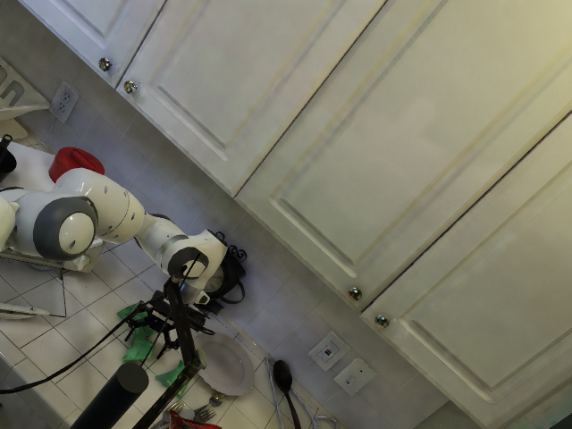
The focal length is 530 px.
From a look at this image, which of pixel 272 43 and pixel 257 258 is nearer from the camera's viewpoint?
pixel 272 43

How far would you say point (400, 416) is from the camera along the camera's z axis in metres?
1.553

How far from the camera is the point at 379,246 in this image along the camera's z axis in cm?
112.4

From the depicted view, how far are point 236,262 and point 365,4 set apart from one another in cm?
83.9

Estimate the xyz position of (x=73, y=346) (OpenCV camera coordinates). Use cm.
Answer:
(-50.0, 31.0, 125.1)

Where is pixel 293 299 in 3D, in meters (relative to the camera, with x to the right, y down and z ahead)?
(0.023, 0.253, 1.574)

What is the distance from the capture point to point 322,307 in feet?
5.082

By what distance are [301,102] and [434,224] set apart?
36.9 cm

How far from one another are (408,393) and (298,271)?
1.546 feet

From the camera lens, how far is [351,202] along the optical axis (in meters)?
1.116

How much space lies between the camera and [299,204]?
115.6cm

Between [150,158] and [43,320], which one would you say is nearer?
[43,320]

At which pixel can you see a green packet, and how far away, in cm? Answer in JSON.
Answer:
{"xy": [135, 350], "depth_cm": 132.1}

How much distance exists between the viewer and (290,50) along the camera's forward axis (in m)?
1.078

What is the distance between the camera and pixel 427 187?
3.465 feet

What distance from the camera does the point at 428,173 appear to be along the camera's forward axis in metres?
1.048

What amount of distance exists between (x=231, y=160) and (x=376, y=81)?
1.187ft

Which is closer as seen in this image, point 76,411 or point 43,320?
point 76,411
